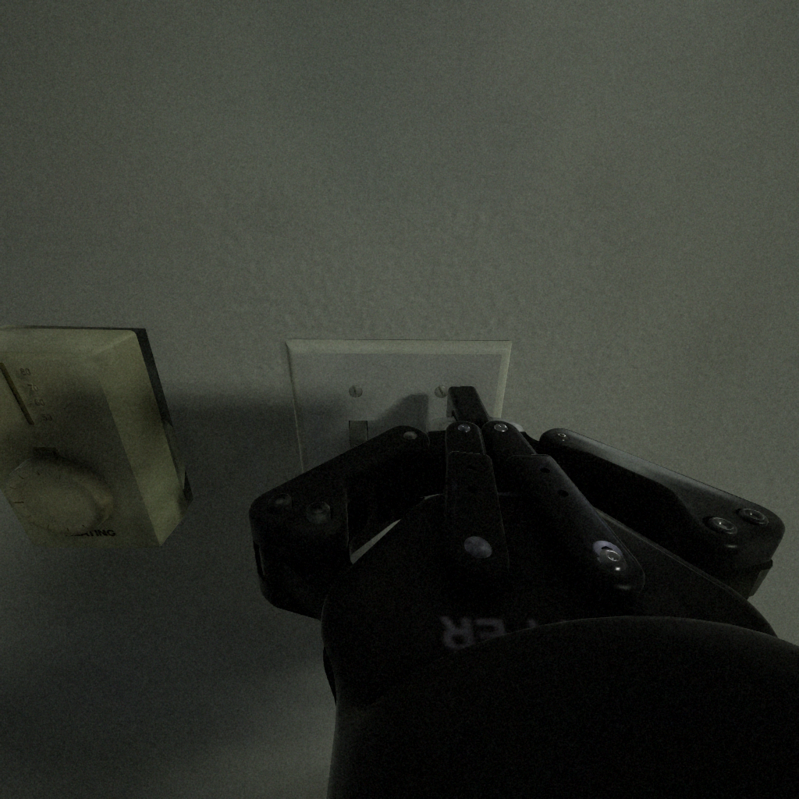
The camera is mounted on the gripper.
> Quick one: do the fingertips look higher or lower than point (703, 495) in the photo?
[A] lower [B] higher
[B] higher
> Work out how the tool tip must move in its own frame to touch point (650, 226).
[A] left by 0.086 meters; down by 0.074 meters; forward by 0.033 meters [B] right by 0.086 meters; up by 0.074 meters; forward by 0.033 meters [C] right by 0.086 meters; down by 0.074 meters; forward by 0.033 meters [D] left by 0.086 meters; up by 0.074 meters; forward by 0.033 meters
[B] right by 0.086 meters; up by 0.074 meters; forward by 0.033 meters
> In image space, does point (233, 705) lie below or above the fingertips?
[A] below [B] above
[A] below
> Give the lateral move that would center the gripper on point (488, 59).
Right by 0.006 meters
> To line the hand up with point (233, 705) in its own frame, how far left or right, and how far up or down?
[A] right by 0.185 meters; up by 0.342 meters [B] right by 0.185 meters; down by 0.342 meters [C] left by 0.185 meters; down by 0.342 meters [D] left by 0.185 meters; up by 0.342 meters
[C] left by 0.185 meters; down by 0.342 meters
